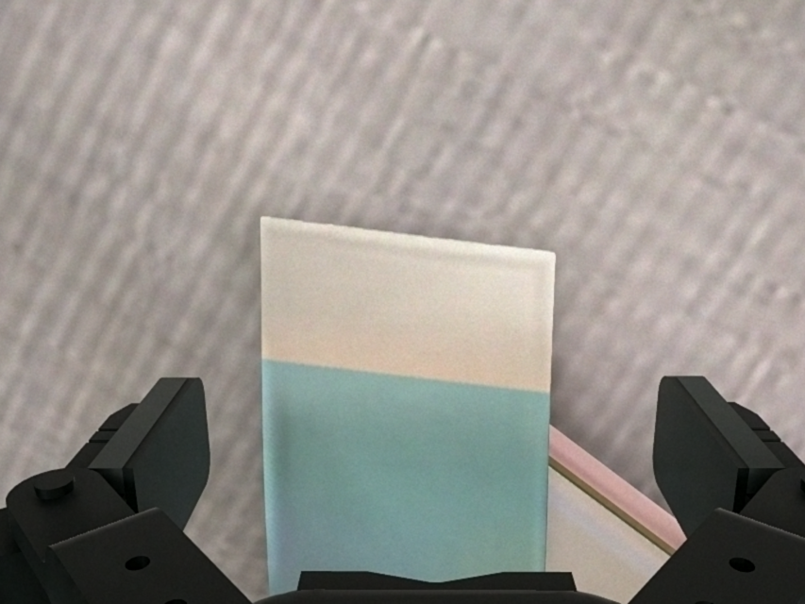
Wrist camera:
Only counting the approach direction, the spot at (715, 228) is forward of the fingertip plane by 80 millimetres.
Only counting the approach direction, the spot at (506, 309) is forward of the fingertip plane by 34 millimetres.
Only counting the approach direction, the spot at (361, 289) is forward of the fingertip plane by 35 millimetres.
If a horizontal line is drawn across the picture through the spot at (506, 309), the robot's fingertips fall below it.
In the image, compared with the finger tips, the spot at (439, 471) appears lower.
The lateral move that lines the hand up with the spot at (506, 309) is 18 millimetres right.
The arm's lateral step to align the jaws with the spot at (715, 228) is 82 millimetres right.
